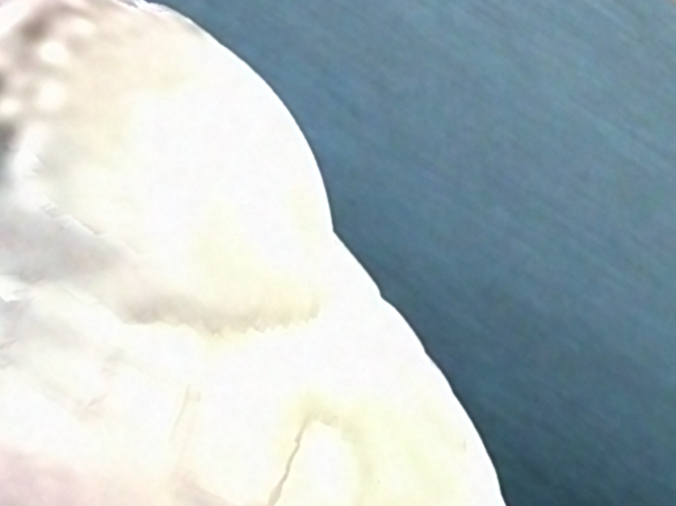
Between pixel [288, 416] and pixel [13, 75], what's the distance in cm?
My estimate is 4cm.
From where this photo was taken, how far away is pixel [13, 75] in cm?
32cm from the camera.
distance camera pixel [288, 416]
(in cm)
Roughly 31cm from the viewpoint.
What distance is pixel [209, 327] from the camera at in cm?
The depth is 31cm.
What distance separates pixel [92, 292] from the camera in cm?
Estimated at 31cm.
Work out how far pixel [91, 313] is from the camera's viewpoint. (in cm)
Looks like 30cm.
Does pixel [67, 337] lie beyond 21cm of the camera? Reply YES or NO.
YES
